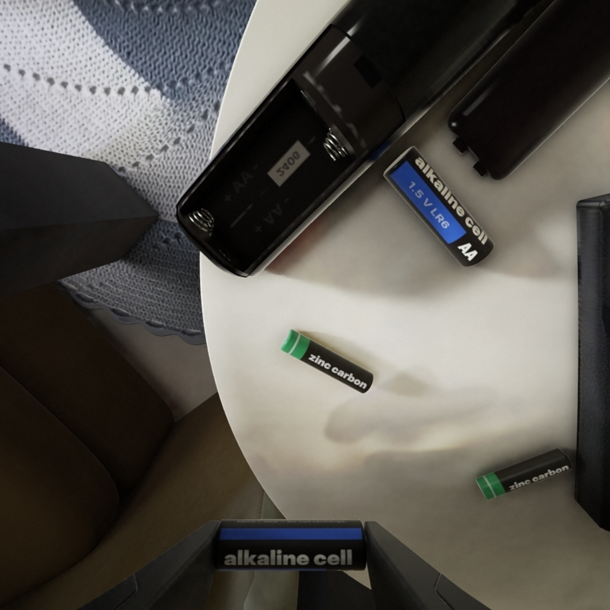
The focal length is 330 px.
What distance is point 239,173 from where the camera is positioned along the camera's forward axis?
4.52 inches

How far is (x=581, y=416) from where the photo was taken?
156 mm

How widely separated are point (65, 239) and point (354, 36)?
0.495 m

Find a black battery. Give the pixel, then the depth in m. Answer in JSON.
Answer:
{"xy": [332, 545], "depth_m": 0.105}

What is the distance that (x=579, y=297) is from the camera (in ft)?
0.459

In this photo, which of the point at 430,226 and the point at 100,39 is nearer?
the point at 430,226

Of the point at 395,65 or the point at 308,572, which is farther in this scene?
the point at 308,572

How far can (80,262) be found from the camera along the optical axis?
554 mm

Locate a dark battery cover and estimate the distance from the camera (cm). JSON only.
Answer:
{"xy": [524, 83], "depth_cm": 11.1}

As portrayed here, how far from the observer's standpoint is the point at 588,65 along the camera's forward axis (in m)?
0.109

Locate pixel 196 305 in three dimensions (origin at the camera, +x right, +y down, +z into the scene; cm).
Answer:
(-24.7, 0.2, 74.9)

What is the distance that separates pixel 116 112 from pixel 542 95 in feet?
2.453

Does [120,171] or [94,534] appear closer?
[94,534]

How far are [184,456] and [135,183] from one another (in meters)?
0.544

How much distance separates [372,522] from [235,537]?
1.81 inches

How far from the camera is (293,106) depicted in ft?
0.353

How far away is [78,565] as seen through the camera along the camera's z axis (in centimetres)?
52.6

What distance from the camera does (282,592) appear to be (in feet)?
0.990

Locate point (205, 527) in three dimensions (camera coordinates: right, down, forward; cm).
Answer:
(-3.3, 7.3, 10.8)

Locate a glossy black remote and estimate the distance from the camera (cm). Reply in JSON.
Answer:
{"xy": [239, 208], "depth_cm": 11.9}
